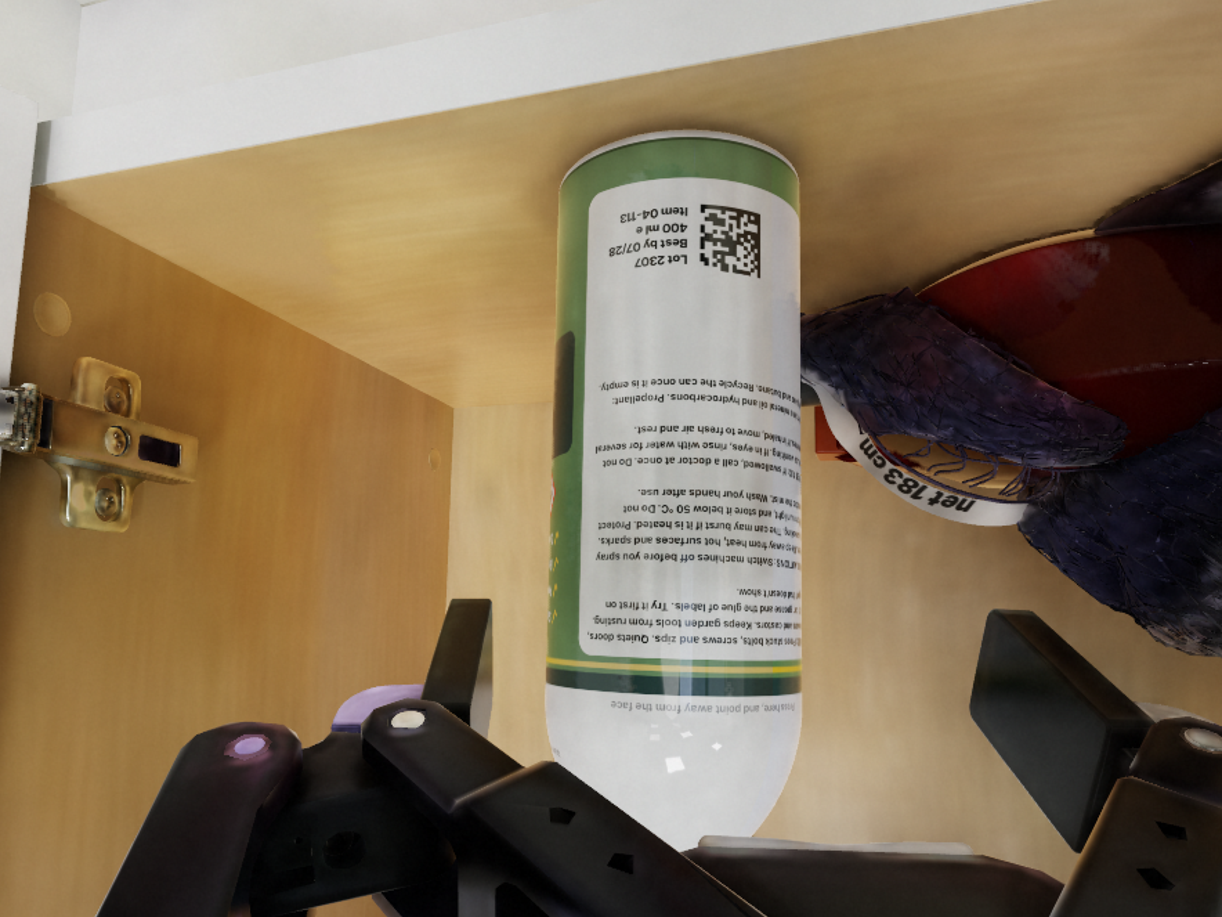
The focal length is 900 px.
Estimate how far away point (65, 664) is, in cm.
26.6
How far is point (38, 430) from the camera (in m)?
0.24
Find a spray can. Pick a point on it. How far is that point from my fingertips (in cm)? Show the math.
Where the fingertips would meet: at (723, 622), depth ≈ 17.1 cm
Spray can: at (705, 665), depth ≈ 19.9 cm
Ahead = object depth - fingertip depth = 19.9 - 17.1 = 2.8 cm
Right of the fingertips ≈ 0.1 cm
Down from the fingertips ≈ 1.3 cm
Distance = √(ahead² + right² + down²) = √(2.8² + 0.1² + 1.3²) = 3.1 cm
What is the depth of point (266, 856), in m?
0.11
